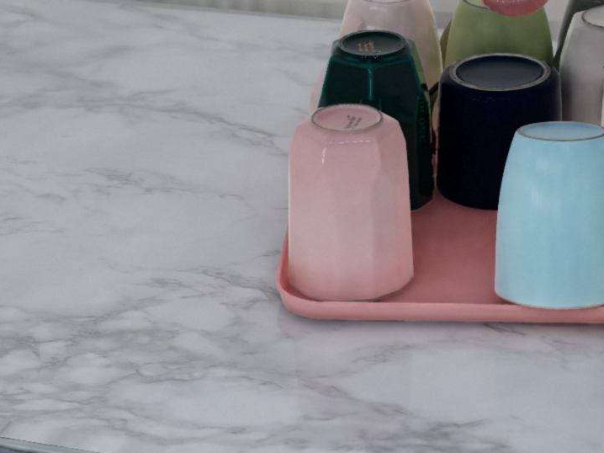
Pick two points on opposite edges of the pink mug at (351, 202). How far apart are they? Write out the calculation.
Actual span: about 7.8 cm
Endpoints: (288, 202), (409, 202)
Apparent span = 409 - 288 = 121 px
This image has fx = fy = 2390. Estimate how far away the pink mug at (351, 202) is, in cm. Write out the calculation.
Depth = focal length * actual span / apparent span = 2390 * 7.8 / 121 = 154.1 cm
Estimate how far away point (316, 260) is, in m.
1.542
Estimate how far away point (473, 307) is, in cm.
151.0
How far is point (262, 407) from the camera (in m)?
1.443
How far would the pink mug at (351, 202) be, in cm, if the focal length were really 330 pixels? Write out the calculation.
Depth = focal length * actual span / apparent span = 330 * 7.8 / 121 = 21.3 cm
